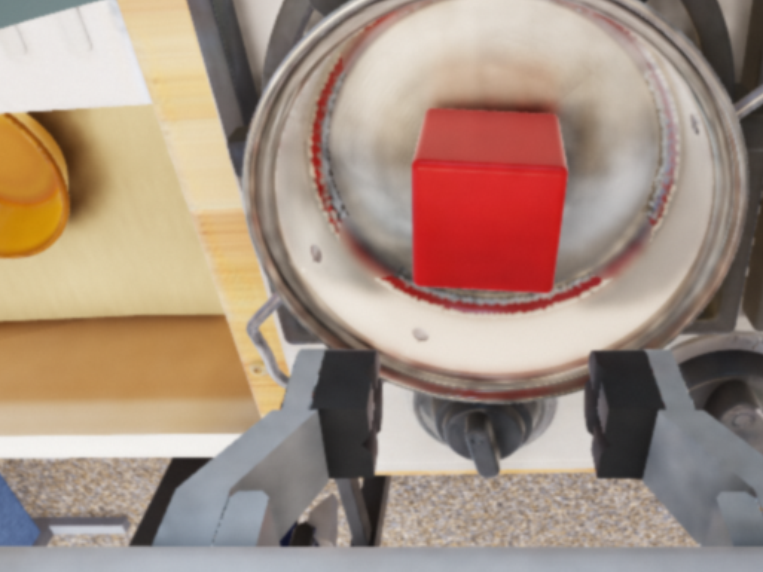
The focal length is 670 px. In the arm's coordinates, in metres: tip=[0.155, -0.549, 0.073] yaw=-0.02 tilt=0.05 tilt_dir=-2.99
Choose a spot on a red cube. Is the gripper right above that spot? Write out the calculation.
Red cube: at (484, 228)
Going straight down, the gripper lands at: (487, 240)
Error right in the image: about 0.000 m
Error up in the image: about 0.023 m
Image right, in the arm's axes = (cos(yaw), sin(yaw)) = (cos(-0.02), sin(-0.02)) = (1.000, -0.020)
Image up, in the arm's axes = (-sin(yaw), cos(yaw)) = (0.020, 1.000)
Move = error right * image right + error up * image up = 0.000 * (1.000, -0.020) + 0.023 * (0.020, 1.000) = (0.000, 0.023) m
New position = tip + move = (0.155, -0.549) + (0.000, 0.023) = (0.155, -0.526) m
Distance to move = sqrt(0.000^2 + 0.023^2) = 0.023 m
Lined up (within 0.02 m)? 0.023 >= 0.02, so no
